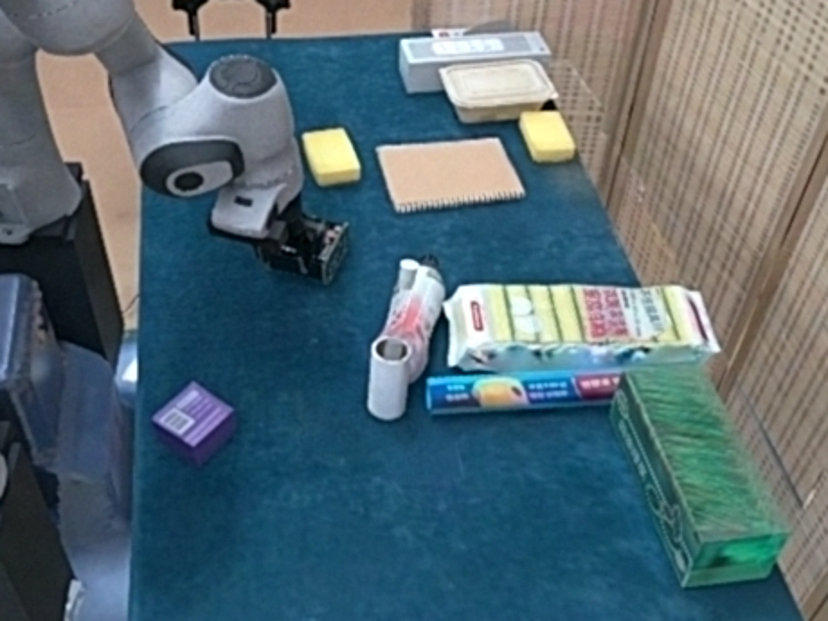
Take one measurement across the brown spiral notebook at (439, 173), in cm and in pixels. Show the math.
True span ≈ 21.0 cm
Endpoints: (385, 180), (511, 165)
Span in pixels = sqrt((511 - 385)^2 + (180 - 165)^2) = 127 px
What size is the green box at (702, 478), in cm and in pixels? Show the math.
True span ≈ 26.4 cm
Endpoints: (653, 363), (745, 579)
Span in pixels = sqrt((745 - 653)^2 + (579 - 363)^2) = 235 px
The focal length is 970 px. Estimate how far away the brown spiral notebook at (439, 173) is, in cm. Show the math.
Depth = focal length * true span / span in pixels = 970 * 21.0 / 127 = 160.4 cm
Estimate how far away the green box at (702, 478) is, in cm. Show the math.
Depth = focal length * true span / span in pixels = 970 * 26.4 / 235 = 109.0 cm
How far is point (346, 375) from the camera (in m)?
1.263
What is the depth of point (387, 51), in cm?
183.1
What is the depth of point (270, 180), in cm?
111.0
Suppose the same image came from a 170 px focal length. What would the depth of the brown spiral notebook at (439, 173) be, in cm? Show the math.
Depth = focal length * true span / span in pixels = 170 * 21.0 / 127 = 28.1 cm
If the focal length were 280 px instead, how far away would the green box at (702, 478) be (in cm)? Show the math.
Depth = focal length * true span / span in pixels = 280 * 26.4 / 235 = 31.5 cm
